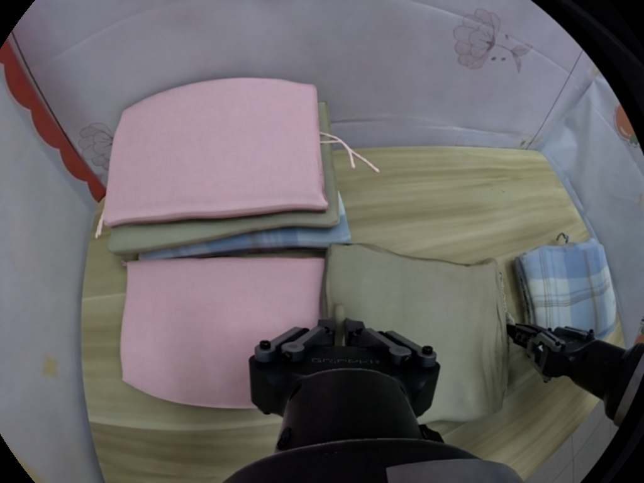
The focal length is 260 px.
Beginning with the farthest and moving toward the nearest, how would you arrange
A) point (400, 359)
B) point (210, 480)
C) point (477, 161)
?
point (477, 161)
point (210, 480)
point (400, 359)

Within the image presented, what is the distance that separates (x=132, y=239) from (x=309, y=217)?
0.195 m

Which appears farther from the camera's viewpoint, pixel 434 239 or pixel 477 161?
pixel 477 161

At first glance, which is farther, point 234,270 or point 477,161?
point 477,161

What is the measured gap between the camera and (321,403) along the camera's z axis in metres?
0.065

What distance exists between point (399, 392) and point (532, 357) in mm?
234

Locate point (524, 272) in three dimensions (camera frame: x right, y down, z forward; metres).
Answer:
(0.301, 0.045, 0.302)

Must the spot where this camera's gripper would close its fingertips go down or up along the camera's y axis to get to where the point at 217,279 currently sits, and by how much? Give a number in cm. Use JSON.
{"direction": "up", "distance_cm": 2.9}

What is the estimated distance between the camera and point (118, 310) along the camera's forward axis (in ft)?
0.832

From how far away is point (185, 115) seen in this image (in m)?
0.229

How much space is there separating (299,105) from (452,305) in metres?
0.273

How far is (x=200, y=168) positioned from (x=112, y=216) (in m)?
0.118

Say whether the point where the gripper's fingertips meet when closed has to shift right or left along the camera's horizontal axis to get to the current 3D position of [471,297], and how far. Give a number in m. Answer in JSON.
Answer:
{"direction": "right", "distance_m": 0.156}

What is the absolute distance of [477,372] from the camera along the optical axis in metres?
0.218

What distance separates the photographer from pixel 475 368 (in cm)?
22.1

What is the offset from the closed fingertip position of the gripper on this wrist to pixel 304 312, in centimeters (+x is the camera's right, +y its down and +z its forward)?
(-3.3, 0.2, 2.6)

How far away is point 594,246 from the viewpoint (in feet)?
0.940

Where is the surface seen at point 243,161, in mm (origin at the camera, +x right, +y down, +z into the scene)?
(-73, -74, 224)

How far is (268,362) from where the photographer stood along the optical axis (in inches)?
4.30

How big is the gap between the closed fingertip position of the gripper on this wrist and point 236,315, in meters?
0.102

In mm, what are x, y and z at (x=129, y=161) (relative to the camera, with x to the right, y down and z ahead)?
(-210, -87, 219)

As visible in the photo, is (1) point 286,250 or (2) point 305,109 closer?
(2) point 305,109

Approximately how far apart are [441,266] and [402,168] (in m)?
0.184

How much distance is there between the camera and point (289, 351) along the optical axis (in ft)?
0.364

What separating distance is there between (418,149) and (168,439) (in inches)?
22.15

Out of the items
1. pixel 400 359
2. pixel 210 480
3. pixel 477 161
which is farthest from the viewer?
pixel 477 161

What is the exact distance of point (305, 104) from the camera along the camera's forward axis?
9.66 inches
